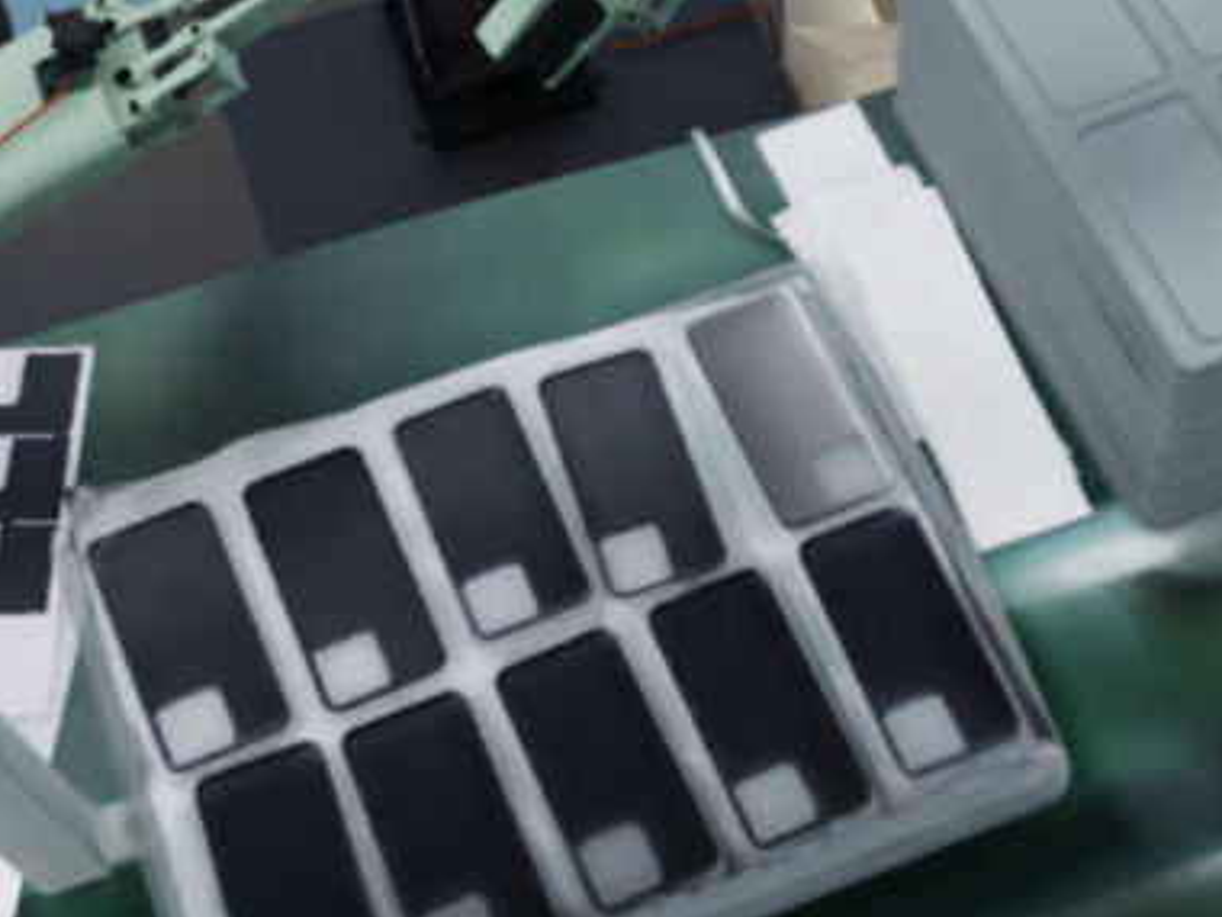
0.2 metres wide hole, the phone cases at pixel x=754, y=374 pass or not
(1) Yes
(2) No
=> 1
